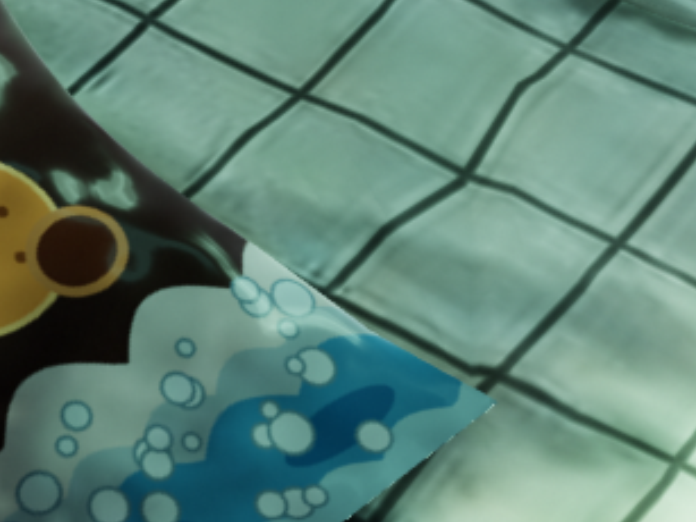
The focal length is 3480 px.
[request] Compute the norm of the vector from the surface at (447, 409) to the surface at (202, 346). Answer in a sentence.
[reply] From the surface at (447, 409) to the surface at (202, 346) it is 47 mm.
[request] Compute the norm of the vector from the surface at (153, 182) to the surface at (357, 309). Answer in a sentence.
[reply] From the surface at (153, 182) to the surface at (357, 309) it is 50 mm.
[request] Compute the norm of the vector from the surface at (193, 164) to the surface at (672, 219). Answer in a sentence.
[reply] From the surface at (193, 164) to the surface at (672, 219) it is 99 mm.
